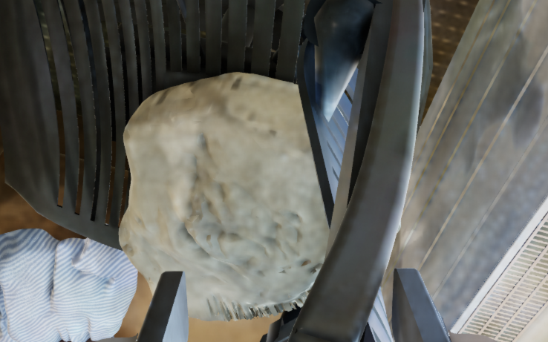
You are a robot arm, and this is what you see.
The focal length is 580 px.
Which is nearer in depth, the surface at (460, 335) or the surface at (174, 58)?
The surface at (460, 335) is nearer.
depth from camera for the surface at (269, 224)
Depth: 0.571 meters.
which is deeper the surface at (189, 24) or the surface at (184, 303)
Looks like the surface at (189, 24).
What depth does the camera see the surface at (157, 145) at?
Its depth is about 0.575 meters.
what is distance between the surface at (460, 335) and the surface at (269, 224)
My estimate is 0.440 meters.
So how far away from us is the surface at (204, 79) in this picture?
About 0.626 meters from the camera.
